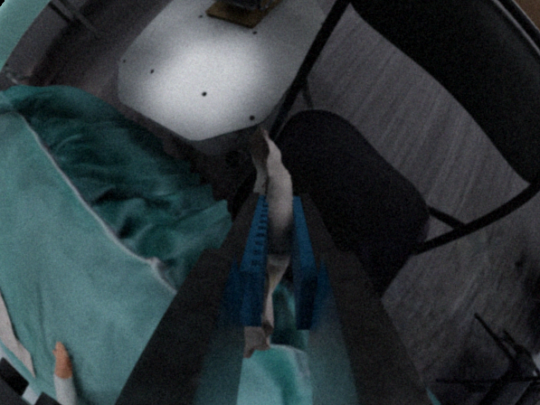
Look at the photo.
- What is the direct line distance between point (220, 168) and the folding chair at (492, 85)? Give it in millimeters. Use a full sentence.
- Going straight from point (220, 168) to the folding chair at (492, 85) covers 879 mm.
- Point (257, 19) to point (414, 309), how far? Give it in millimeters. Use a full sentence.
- distance from point (257, 19) to point (414, 309) is roughly 1256 mm
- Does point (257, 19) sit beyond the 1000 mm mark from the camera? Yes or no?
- no
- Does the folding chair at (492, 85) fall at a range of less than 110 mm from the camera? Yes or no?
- no
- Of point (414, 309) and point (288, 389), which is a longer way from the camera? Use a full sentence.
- Seen from the camera, of point (414, 309) and point (288, 389) the further one is point (414, 309).
